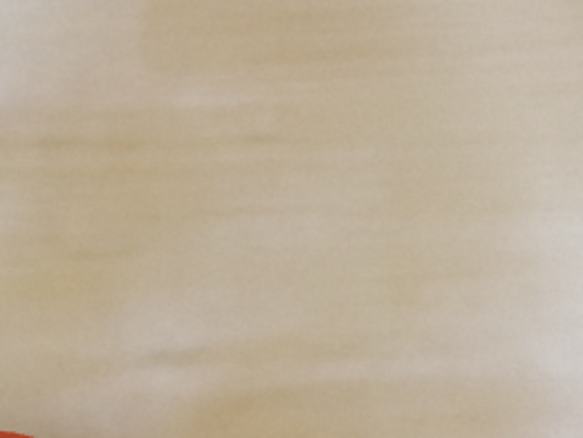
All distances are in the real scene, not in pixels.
what is distance between point (442,144) and point (510,284)
Use a full sentence. The direct distance between point (442,144) and point (510,284) works out to 27 mm.
Camera-to-point (512,174) range? Use a full sentence. Along the camera's viewing axis, point (512,174) is 242 mm out.
which of point (516,387) and point (160,66) does the camera see from farther away
Use a full sentence. Between point (516,387) and point (160,66), the more distant from the lens is point (160,66).
